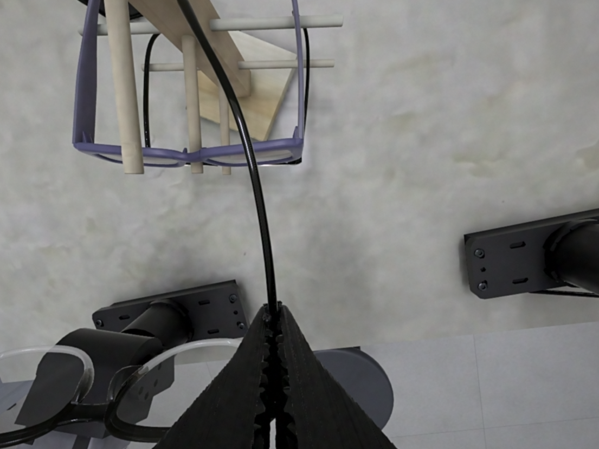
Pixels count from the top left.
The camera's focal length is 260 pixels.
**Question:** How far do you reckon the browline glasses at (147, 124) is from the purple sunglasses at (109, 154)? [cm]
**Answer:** 8.1 centimetres

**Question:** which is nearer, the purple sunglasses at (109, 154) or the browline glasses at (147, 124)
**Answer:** the purple sunglasses

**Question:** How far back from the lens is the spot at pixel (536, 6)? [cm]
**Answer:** 27.2 centimetres

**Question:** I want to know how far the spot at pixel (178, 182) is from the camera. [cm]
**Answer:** 31.0 centimetres

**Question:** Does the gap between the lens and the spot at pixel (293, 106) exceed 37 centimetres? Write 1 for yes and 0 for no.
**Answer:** 0

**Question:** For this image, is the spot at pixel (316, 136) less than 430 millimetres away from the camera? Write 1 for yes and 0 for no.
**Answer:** 1

